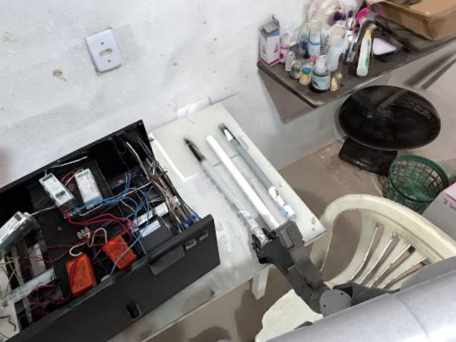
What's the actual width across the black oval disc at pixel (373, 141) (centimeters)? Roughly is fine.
36 centimetres
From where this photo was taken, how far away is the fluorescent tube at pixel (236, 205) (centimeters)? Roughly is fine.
91 centimetres
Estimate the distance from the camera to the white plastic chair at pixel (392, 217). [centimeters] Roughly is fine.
86 centimetres
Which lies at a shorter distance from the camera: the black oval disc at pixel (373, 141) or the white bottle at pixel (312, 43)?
The white bottle
